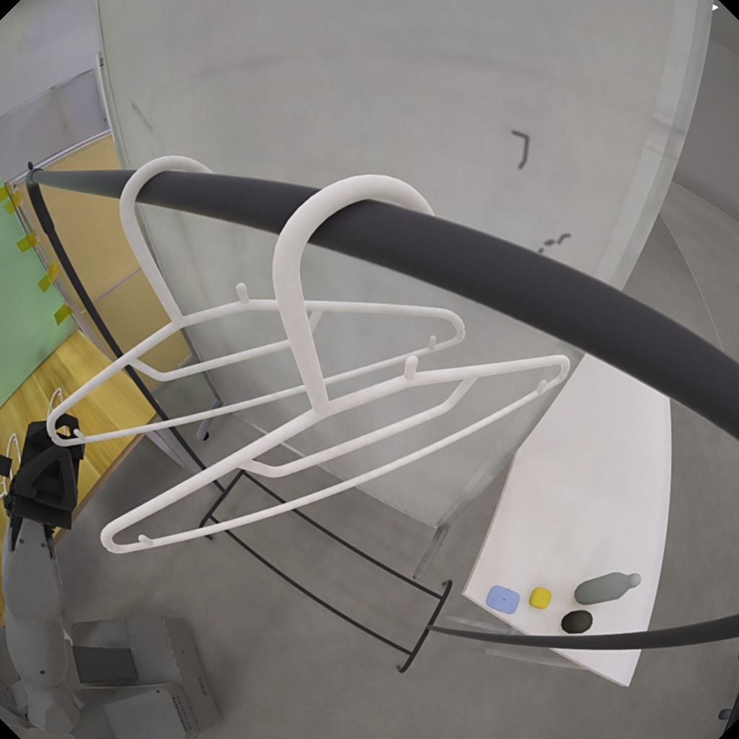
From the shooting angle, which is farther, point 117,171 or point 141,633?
point 141,633

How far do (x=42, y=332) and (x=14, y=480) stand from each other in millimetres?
1198

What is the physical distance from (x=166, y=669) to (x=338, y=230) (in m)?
1.434

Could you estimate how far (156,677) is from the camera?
2.347ft

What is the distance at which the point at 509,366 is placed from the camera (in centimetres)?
20.9

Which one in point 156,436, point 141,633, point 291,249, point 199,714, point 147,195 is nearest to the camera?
point 291,249

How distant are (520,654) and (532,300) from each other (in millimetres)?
1199

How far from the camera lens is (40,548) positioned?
24.5 cm

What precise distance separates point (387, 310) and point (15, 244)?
1.478 meters

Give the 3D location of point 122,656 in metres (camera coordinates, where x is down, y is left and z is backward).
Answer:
(0.989, 0.852, -0.697)

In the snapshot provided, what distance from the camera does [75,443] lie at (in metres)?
0.230

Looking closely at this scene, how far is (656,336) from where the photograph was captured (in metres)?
0.062

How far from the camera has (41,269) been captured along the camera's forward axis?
89.3 cm

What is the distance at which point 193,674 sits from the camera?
0.813 metres

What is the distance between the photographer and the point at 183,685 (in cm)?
71.6

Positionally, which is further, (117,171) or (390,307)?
(390,307)

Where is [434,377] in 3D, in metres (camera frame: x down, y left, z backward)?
(0.004, -0.033, -0.176)

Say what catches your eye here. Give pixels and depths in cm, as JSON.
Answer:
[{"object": "white hanger", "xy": [178, 319], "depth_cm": 19.2}, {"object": "black clothes rack", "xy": [692, 359], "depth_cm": 5.8}]
